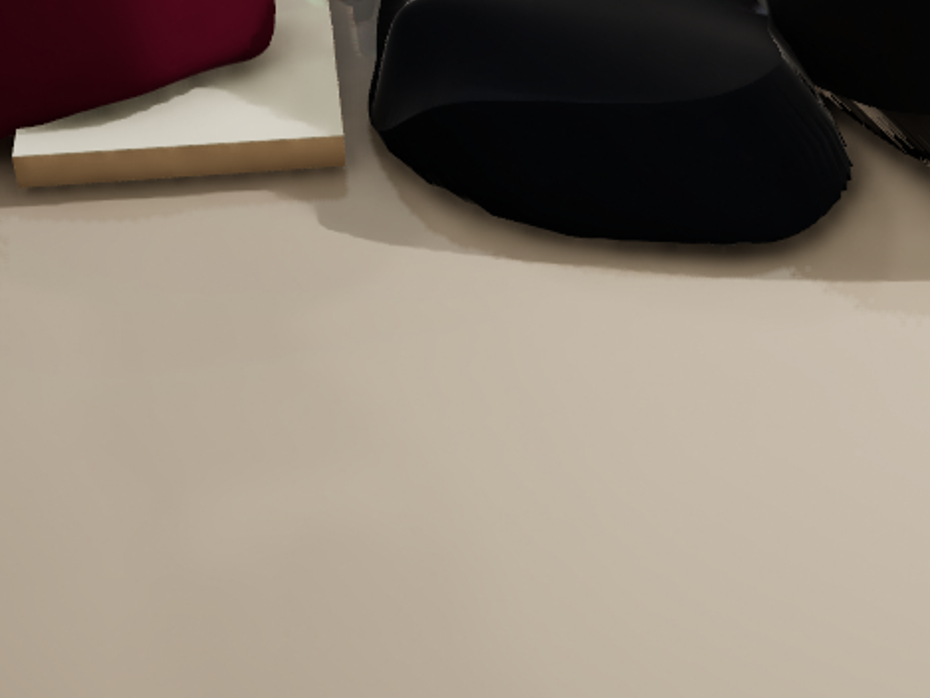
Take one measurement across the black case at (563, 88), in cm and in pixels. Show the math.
Actual size ≈ 19.8 cm
Opposite edges: (371, 81), (820, 98)
Size in pixels = √((820 − 371)² + (98 − 81)²) = 449 px
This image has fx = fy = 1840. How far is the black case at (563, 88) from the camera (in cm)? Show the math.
Distance from the camera = focal length × actual size / size in pixels = 1840 × 19.8 / 449 = 81.1 cm
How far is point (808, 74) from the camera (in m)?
0.852
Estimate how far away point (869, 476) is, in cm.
65.2
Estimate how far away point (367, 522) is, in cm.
62.1
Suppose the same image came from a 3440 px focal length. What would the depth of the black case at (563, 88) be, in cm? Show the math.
Distance from the camera = focal length × actual size / size in pixels = 3440 × 19.8 / 449 = 151.7 cm
